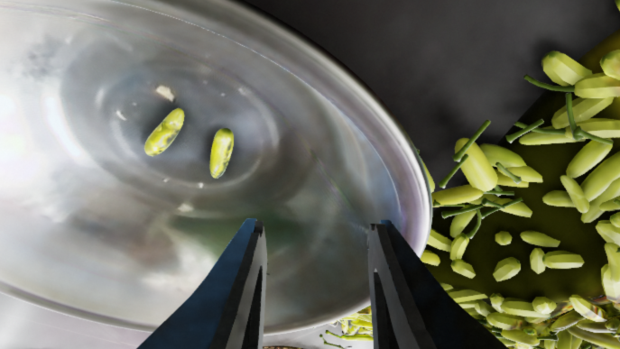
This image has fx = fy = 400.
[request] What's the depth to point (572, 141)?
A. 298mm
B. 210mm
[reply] B
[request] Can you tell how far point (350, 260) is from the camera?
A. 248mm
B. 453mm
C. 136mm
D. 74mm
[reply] A
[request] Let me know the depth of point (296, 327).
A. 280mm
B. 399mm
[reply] A
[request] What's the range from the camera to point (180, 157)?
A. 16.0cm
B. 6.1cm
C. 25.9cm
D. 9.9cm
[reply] C
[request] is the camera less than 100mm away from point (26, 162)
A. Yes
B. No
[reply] B
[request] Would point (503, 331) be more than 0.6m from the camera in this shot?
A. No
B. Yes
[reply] A
